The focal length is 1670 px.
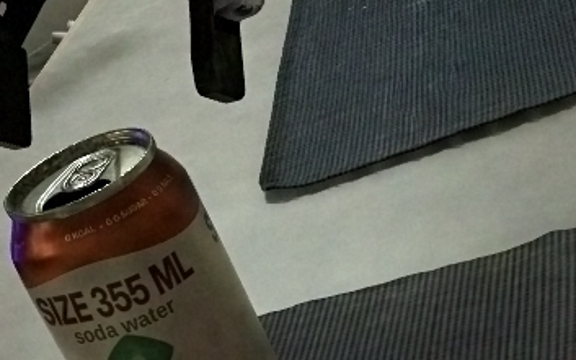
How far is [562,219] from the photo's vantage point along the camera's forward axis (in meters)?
0.663

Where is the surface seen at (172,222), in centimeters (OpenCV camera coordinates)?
(-3.7, 1.4, 54.0)

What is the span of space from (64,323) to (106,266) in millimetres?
30

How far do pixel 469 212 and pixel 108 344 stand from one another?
0.208m

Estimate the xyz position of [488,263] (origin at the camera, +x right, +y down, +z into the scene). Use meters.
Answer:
(0.078, 0.032, 0.649)

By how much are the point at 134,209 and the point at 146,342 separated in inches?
1.78

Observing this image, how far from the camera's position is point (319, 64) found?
0.919 m

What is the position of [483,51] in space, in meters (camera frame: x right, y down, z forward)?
(0.098, -0.064, 0.841)

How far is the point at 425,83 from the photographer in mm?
835

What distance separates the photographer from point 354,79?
0.878m

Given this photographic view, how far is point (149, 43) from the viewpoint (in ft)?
3.567

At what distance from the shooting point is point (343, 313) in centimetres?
65.9

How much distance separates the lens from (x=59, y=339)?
55.7 cm

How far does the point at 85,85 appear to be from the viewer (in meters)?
1.062

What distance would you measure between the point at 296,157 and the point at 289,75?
0.112 meters

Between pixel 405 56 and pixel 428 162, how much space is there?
0.434 feet

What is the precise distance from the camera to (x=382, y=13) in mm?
950
